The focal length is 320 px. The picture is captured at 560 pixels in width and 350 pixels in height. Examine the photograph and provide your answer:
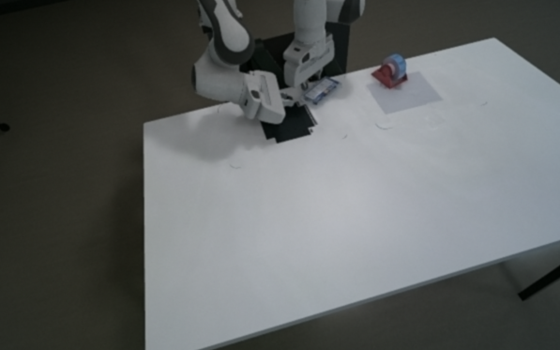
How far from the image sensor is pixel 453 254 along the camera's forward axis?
2.229 ft

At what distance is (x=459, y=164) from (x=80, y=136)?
7.290ft

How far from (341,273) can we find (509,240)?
35.9 cm

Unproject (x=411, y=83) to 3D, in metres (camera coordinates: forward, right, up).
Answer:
(1.034, 0.412, 0.285)

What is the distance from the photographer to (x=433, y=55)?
3.668ft

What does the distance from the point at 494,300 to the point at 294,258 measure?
107.0 cm

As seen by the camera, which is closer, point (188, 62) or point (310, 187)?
point (310, 187)

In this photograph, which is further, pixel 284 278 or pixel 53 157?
pixel 53 157

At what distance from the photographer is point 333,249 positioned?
2.321 ft

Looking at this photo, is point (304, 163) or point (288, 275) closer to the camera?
point (288, 275)

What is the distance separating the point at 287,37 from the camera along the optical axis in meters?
1.81

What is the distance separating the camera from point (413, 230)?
0.72 m

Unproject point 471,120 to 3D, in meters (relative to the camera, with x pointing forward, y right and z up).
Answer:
(0.915, 0.529, 0.150)

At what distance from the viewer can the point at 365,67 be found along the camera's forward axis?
7.702 feet

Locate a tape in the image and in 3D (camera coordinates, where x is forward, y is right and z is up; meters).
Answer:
(390, 70), at (0.993, 0.334, 0.314)

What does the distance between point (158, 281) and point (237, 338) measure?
0.21 metres

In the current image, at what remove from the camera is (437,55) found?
1.12 metres

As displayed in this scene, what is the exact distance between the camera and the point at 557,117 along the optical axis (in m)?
0.90
